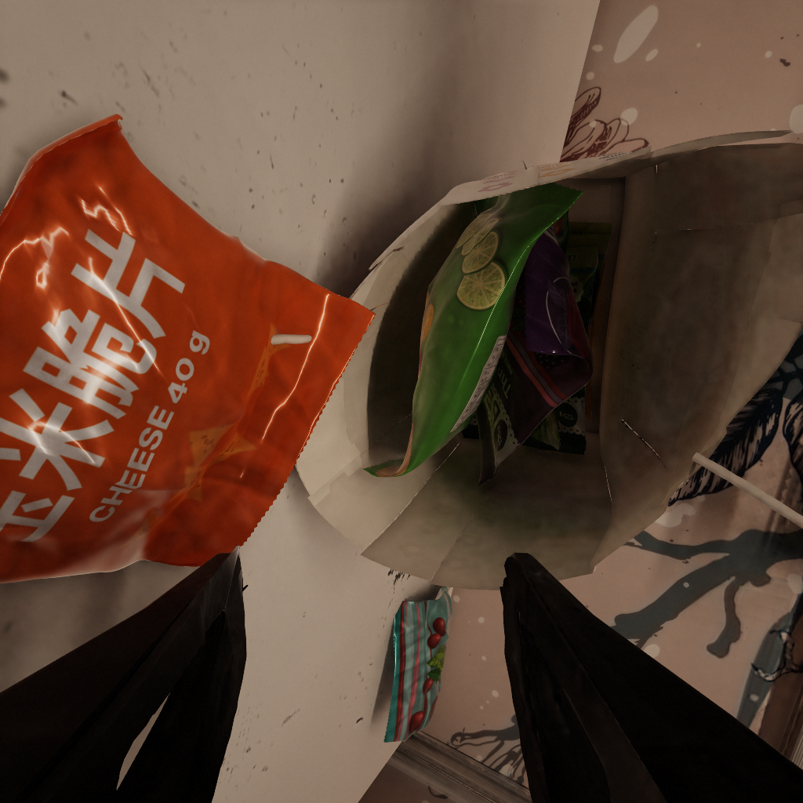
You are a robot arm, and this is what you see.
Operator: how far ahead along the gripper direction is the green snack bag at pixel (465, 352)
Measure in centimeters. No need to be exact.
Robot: 15
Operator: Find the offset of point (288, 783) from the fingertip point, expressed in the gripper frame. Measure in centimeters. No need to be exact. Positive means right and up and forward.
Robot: (-8, -34, +14)
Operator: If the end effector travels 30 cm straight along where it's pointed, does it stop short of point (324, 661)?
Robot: no
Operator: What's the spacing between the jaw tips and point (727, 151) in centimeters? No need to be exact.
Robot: 22
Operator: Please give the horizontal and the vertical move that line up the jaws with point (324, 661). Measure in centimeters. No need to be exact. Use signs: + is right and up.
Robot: (-5, -26)
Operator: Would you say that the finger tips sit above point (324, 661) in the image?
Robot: yes
